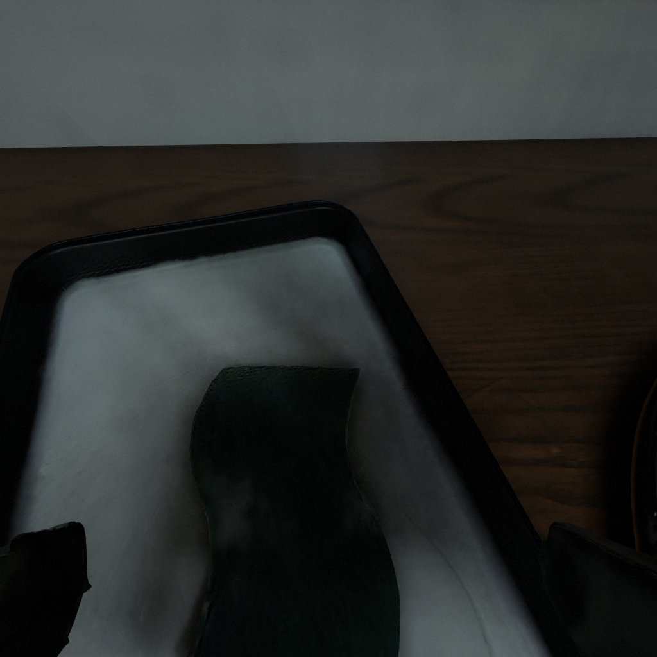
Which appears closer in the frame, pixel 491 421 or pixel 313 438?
pixel 313 438

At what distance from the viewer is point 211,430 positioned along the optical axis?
0.473 ft

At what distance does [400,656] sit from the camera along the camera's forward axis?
0.388ft

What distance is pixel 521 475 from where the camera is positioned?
0.17 m

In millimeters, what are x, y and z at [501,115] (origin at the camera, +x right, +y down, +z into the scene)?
(169, -208, 346)

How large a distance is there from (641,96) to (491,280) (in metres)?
0.29

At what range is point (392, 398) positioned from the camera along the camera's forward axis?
0.17m

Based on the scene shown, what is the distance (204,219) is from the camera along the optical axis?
8.18 inches

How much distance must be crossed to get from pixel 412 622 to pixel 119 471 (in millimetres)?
127

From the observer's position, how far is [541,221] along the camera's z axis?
0.947 ft

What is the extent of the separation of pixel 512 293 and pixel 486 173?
149mm

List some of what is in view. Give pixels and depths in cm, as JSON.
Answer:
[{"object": "green sponge", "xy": [313, 527], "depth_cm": 12.5}]

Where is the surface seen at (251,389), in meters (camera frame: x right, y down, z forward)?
(-0.034, 0.027, 0.155)

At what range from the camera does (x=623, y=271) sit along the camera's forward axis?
0.26 m

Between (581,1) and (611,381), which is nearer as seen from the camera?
(611,381)

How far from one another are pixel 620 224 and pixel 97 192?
16.84 inches

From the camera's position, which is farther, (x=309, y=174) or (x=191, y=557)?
(x=309, y=174)

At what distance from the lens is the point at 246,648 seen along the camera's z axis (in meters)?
0.11
